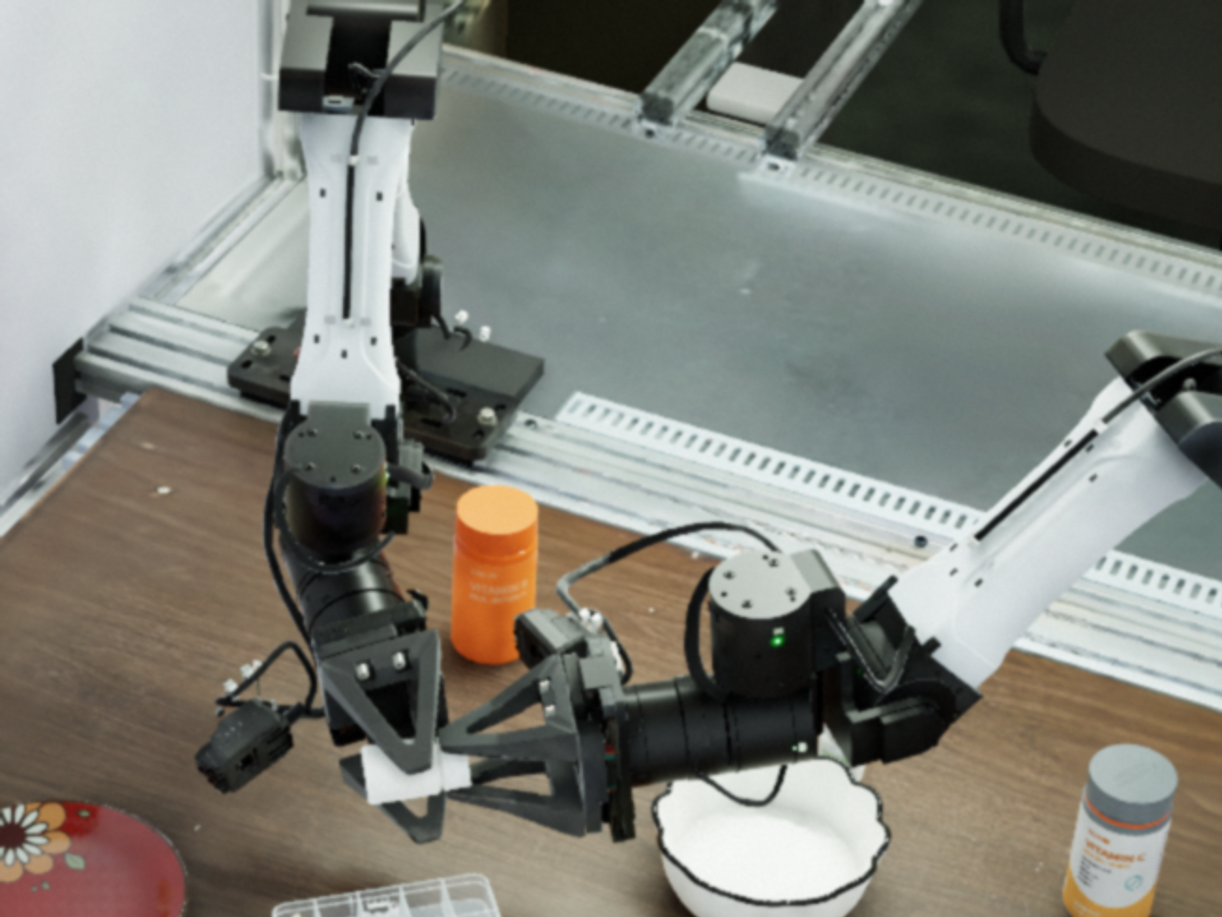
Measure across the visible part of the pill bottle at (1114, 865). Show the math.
True span ≈ 5.2 cm
Endpoints: (1070, 856), (1157, 874)
Span in the image = √((1157 - 1070)² + (874 - 856)²) = 89 px
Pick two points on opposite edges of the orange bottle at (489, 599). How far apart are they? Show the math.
True span ≈ 5.2 cm
Endpoints: (452, 599), (534, 599)
Span in the image = 534 - 452 = 82 px
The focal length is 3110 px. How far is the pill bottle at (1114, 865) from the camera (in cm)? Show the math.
Distance = focal length · true span / span in the image = 3110 · 5.2 / 89 = 181.7 cm
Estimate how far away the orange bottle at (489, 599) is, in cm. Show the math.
Distance = focal length · true span / span in the image = 3110 · 5.2 / 82 = 197.2 cm
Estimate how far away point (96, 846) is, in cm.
181.5
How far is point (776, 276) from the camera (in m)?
2.371
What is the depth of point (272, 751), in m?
1.749
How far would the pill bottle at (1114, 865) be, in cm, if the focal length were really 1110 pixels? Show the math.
Distance = focal length · true span / span in the image = 1110 · 5.2 / 89 = 64.9 cm
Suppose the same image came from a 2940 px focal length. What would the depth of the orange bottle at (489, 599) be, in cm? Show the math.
Distance = focal length · true span / span in the image = 2940 · 5.2 / 82 = 186.4 cm
